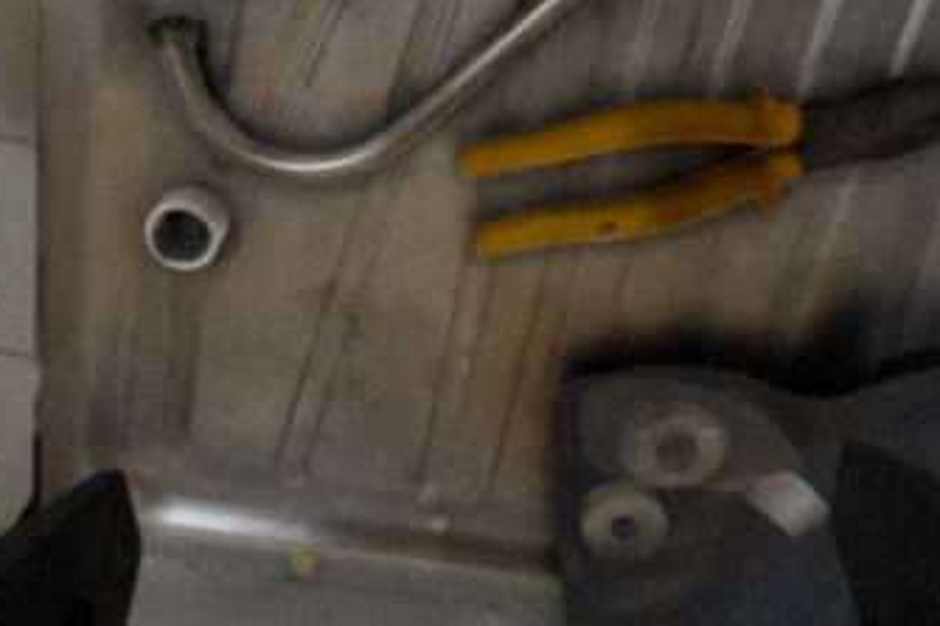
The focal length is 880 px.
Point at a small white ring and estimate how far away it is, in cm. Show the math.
Location: (192, 251)
Edge pixels: (165, 263), (207, 190)
Apparent size = sqrt((207 - 165)^2 + (263 - 190)^2) = 84 px
Physical size ≈ 3.4 cm
Distance from the camera = focal length * physical size / apparent size = 880 * 3.4 / 84 = 35.6 cm
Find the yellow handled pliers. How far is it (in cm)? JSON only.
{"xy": [893, 116], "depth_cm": 35.0}
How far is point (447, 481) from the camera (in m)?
0.43
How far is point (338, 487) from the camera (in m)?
0.43
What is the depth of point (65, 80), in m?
0.34
